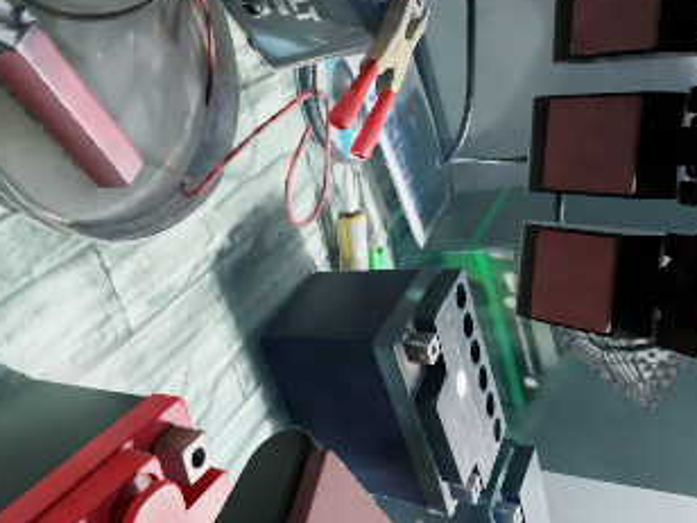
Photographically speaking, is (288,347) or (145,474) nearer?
(145,474)

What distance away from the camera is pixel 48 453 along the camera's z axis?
0.555 feet

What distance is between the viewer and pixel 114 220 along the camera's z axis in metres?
0.257

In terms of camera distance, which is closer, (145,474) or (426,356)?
(145,474)

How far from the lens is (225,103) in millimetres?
312

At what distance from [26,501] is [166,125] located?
0.186 m

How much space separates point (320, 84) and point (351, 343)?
6.54 inches

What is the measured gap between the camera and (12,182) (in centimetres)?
21.4

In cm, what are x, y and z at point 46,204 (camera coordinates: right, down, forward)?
(-11.8, -2.2, 22.7)

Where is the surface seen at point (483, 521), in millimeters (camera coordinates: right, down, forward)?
(72, 154, 421)

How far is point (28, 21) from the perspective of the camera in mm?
197

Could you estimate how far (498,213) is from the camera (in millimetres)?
512

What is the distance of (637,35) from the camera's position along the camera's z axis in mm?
163

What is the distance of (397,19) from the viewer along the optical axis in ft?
1.012

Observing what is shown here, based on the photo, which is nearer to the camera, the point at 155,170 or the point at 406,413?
the point at 155,170

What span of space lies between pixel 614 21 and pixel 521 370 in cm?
36.5
